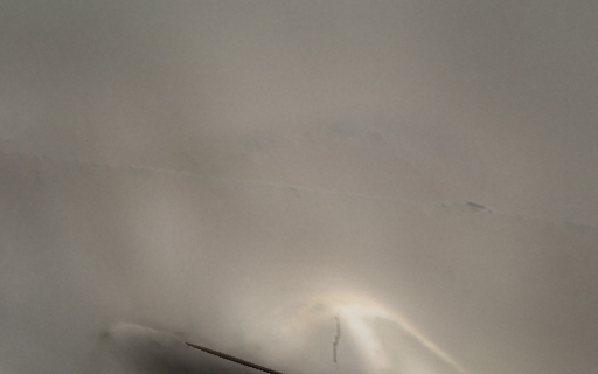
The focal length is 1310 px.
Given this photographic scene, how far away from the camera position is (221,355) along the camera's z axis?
1372mm

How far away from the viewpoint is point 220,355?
137.3 centimetres
